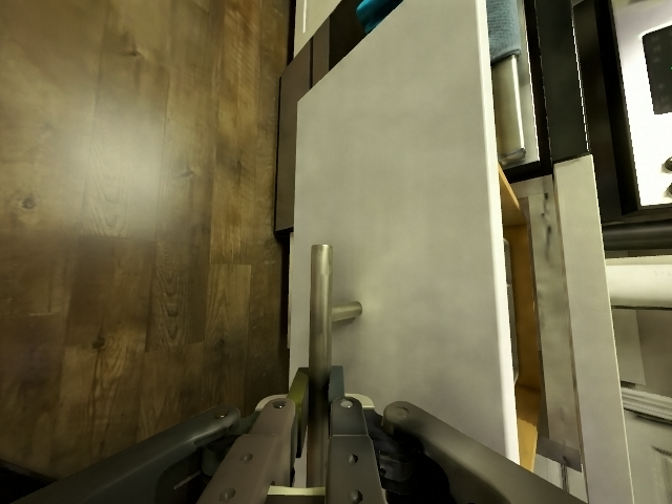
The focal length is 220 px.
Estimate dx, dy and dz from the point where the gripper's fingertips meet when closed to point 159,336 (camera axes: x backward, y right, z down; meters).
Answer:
(-0.539, -0.531, 0.181)

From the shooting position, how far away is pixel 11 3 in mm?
514

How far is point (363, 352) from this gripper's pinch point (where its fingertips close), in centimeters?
3.1

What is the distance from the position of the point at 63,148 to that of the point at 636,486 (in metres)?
1.836

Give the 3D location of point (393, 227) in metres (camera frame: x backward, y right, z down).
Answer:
(-0.124, 0.033, -0.014)

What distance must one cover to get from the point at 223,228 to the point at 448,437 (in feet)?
2.914

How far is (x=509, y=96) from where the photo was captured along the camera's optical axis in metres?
0.342

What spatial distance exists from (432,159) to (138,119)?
3.037 feet

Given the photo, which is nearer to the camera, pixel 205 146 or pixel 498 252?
pixel 498 252

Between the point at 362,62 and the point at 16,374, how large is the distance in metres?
0.902

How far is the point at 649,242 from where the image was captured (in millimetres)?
583

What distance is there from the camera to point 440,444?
6.1 centimetres

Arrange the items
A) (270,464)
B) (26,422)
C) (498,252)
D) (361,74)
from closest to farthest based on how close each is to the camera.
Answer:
(270,464) → (498,252) → (361,74) → (26,422)

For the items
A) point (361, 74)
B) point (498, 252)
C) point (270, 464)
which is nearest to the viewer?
point (270, 464)

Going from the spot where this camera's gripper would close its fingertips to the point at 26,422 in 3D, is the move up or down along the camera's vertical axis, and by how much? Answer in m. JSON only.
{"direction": "down", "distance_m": 0.309}

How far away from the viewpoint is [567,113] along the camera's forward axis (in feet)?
1.073

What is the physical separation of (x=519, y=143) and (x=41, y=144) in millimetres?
1029

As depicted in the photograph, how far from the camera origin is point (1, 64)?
500mm

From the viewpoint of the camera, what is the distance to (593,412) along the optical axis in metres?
0.291

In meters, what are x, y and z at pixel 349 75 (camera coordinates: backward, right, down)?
(-0.161, 0.010, -0.131)

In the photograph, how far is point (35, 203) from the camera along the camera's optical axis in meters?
0.519

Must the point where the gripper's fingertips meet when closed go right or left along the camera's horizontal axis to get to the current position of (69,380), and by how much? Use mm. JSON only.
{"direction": "left", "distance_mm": 650}

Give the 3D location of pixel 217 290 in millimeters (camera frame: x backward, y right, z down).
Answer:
(-786, -427, 139)

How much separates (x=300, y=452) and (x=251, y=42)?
4.459 ft

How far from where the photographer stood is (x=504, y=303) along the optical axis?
0.094 meters

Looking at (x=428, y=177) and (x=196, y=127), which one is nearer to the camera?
(x=428, y=177)

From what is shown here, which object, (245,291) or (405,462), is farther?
(245,291)
